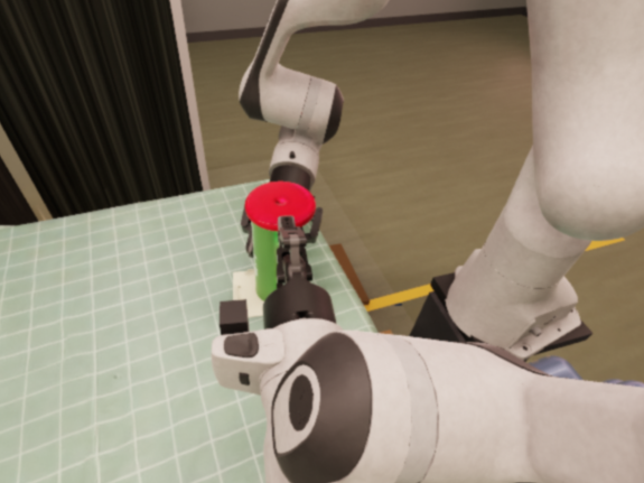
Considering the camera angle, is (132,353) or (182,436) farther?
(132,353)

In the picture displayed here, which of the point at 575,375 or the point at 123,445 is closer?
the point at 123,445

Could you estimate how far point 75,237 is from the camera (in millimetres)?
759

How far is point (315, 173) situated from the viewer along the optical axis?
2.321ft

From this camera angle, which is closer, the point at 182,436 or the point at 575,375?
the point at 182,436

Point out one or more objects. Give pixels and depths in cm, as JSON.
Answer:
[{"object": "red round disc", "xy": [278, 198], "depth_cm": 53.9}]

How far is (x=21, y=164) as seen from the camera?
117.9 cm

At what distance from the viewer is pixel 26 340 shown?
23.98 inches

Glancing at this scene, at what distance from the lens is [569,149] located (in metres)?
0.390

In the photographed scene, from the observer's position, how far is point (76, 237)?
2.490 feet

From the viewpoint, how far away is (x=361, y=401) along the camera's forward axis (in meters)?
0.228

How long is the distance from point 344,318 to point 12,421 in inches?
19.87

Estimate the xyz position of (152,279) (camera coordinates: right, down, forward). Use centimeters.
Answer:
(-31.4, 6.9, 70.8)

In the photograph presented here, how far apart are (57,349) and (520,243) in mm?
703

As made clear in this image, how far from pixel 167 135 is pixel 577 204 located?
1520mm

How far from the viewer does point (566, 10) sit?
0.351m

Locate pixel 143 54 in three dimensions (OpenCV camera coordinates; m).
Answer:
(-0.629, -0.658, 1.296)

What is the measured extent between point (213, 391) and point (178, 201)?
0.442m
